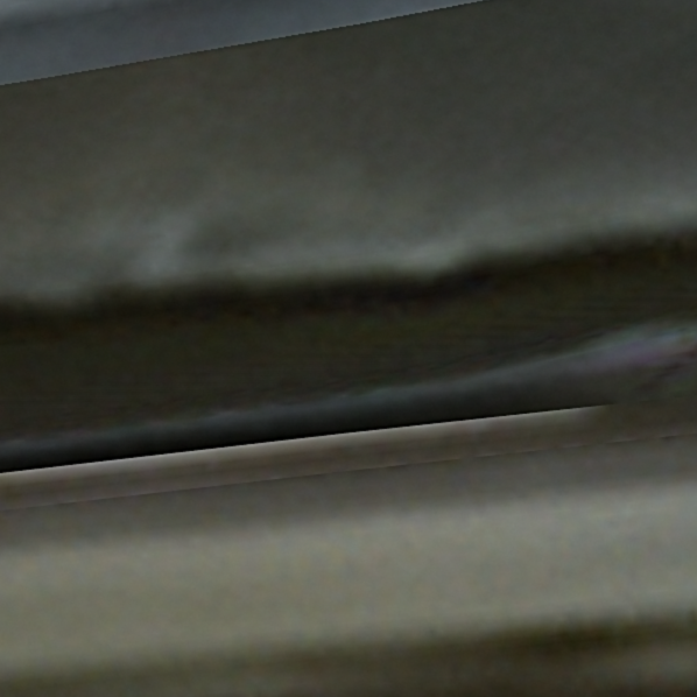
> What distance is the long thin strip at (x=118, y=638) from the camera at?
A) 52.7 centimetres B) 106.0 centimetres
A)
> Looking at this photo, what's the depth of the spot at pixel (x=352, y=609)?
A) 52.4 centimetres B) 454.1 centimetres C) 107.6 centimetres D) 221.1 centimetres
A)
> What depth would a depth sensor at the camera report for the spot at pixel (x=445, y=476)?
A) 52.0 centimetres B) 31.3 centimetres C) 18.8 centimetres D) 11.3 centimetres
A)
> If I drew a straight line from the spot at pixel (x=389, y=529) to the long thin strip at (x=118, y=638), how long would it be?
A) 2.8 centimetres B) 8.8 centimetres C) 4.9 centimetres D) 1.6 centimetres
A)
